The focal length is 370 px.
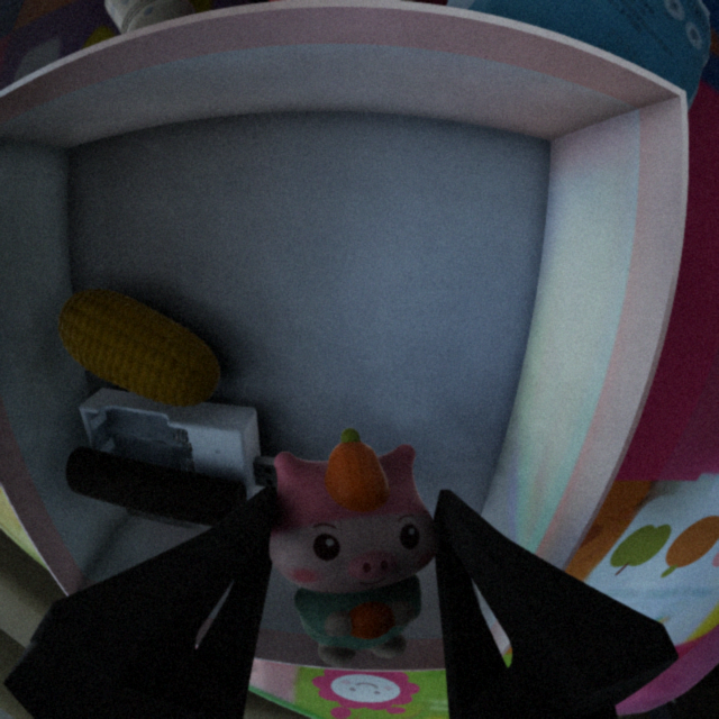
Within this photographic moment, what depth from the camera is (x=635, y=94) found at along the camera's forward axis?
4.8 cm

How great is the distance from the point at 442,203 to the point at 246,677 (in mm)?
151

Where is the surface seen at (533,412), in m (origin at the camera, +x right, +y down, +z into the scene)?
(0.060, 0.018, 0.118)

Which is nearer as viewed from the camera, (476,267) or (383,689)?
(476,267)

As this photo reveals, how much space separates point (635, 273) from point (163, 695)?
0.391ft

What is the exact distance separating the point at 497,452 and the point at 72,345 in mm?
165

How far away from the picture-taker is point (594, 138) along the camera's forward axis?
75mm

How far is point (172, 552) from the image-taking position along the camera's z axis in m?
0.058

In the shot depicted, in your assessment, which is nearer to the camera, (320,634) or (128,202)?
(320,634)

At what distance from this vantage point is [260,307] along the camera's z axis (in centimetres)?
12.5

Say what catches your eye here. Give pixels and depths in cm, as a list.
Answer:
- yellow toy corn [155, 361]: 10.3 cm
- dark cylinder [98, 481]: 10.8 cm

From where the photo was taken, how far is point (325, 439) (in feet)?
0.468

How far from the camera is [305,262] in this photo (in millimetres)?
119

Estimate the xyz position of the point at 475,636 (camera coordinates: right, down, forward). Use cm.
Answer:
(2.9, 7.0, 7.2)

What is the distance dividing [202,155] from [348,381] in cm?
9.6

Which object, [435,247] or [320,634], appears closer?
[320,634]

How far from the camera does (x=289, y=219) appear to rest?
0.114m

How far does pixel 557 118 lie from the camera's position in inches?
3.06
